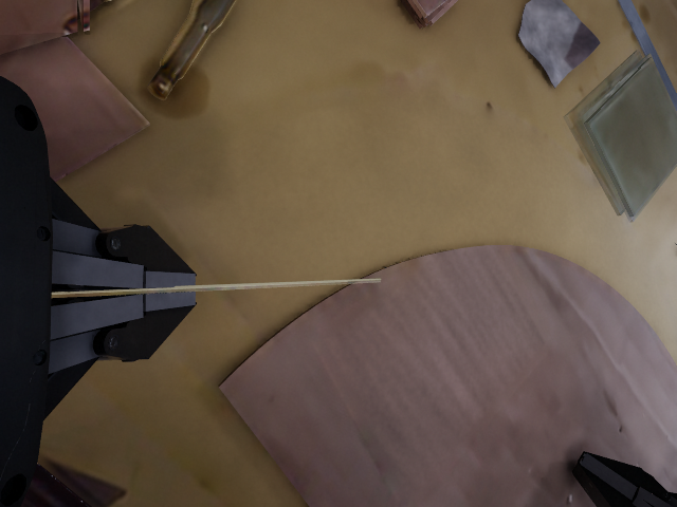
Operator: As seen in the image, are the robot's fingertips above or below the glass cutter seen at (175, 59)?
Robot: Below.
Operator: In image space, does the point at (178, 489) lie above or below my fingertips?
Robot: Below.
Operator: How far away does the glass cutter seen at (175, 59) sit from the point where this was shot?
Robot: 0.198m.
